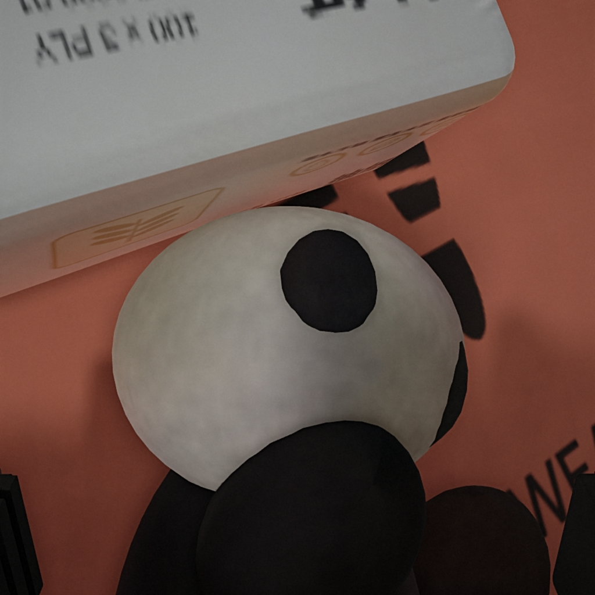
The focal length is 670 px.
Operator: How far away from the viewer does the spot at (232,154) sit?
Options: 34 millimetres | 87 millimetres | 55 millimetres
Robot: 87 millimetres
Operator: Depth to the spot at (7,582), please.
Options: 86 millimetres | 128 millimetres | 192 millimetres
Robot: 86 millimetres
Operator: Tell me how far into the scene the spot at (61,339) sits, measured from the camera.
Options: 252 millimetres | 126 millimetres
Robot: 126 millimetres
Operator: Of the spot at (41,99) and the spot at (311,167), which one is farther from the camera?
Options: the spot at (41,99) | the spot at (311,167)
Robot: the spot at (311,167)
